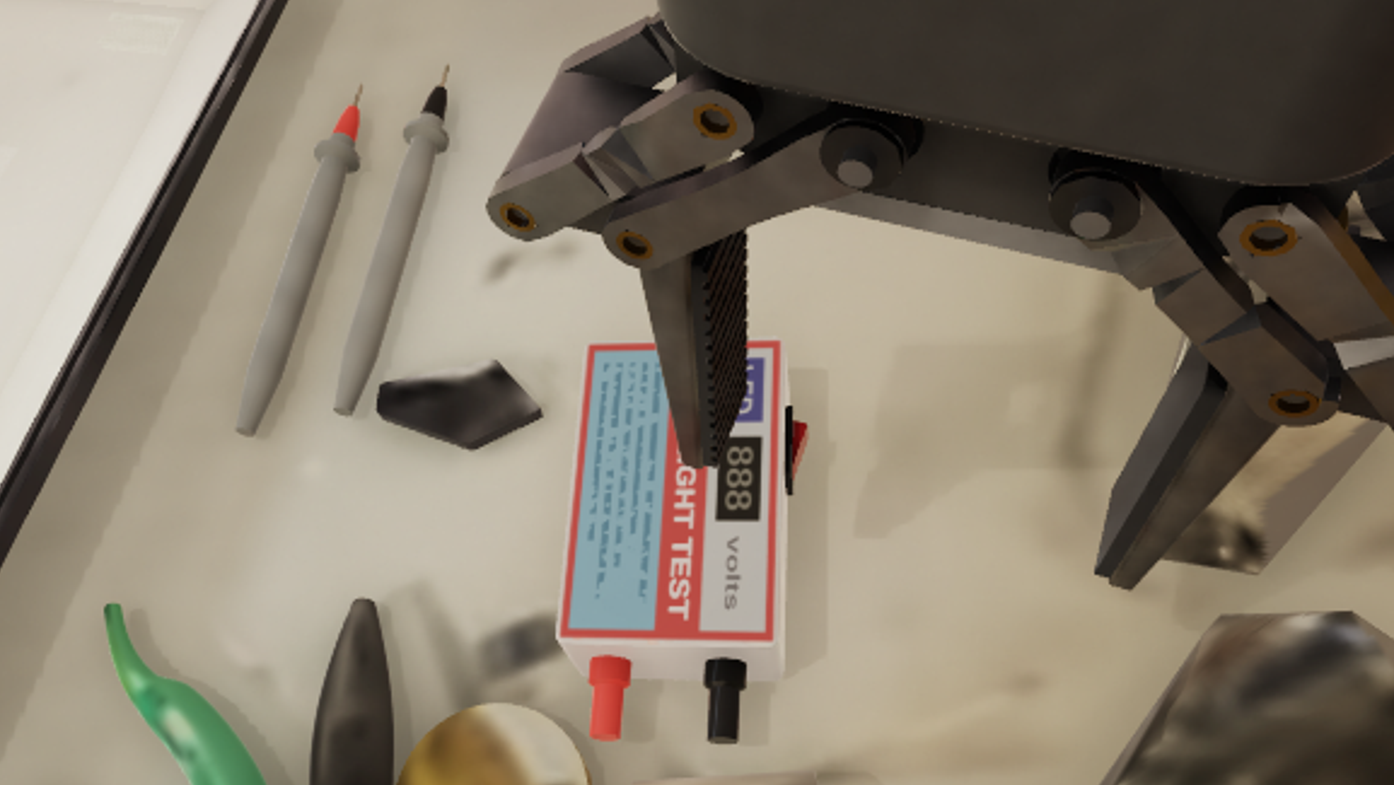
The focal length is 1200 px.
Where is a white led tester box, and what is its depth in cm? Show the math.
Location: (646, 522)
Edges: (566, 526), (787, 548)
Apparent span = √((787 − 566)² + (548 − 526)²) = 222 px
Physical span ≈ 5.8 cm
Distance = focal length × physical span / apparent span = 1200 × 5.8 / 222 = 31.4 cm
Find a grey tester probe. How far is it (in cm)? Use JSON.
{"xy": [303, 274], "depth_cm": 38.9}
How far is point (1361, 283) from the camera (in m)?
0.14
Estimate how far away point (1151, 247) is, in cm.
14.5
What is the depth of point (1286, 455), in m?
0.31
